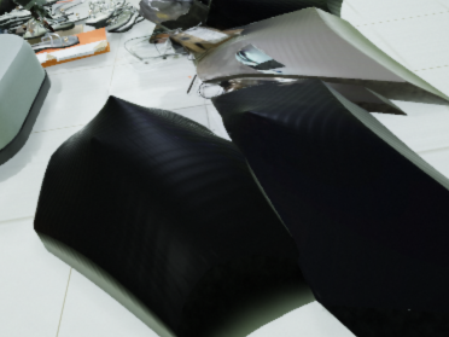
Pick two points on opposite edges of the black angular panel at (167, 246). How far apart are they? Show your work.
True size ≈ 49.4 cm
Edges: (122, 305), (242, 152)
Apparent size = √((242 - 122)² + (305 - 152)²) = 194 px
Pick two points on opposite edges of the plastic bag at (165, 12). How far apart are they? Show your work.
True size ≈ 33.9 cm
Edges: (137, 12), (208, 12)
Apparent size = 208 - 137 = 71 px
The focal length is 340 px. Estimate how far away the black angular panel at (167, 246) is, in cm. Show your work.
Distance from the camera = focal length · true size / apparent size = 340 · 49.4 / 194 = 86.6 cm
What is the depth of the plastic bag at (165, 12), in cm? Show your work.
Distance from the camera = focal length · true size / apparent size = 340 · 33.9 / 71 = 162.3 cm
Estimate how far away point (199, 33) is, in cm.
158.8
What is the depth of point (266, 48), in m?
1.344
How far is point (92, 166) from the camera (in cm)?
93.6
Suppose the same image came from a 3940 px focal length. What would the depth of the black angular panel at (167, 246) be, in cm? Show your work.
Distance from the camera = focal length · true size / apparent size = 3940 · 49.4 / 194 = 1003.3 cm
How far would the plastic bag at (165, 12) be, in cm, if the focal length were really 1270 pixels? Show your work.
Distance from the camera = focal length · true size / apparent size = 1270 · 33.9 / 71 = 606.4 cm
